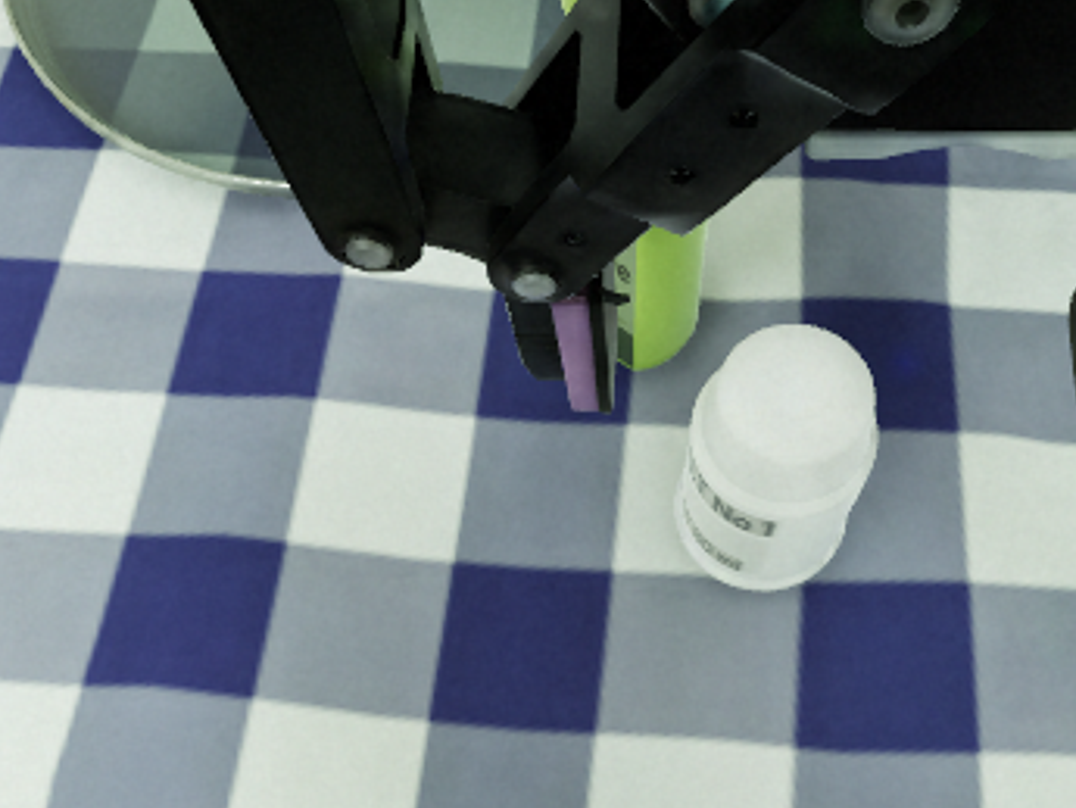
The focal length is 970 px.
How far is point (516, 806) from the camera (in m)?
0.228
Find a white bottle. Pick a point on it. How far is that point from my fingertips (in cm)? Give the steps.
Where the fingertips would meet: at (832, 388), depth ≈ 16.8 cm
White bottle: at (775, 494), depth ≈ 19.6 cm
Ahead = object depth − fingertip depth = 19.6 − 16.8 = 2.8 cm
Right of the fingertips ≈ -0.5 cm
Down from the fingertips ≈ 1.9 cm
Distance = √(ahead² + right² + down²) = √(2.8² + (-0.5)² + 1.9²) = 3.4 cm
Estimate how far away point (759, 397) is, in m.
0.187
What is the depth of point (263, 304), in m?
0.281
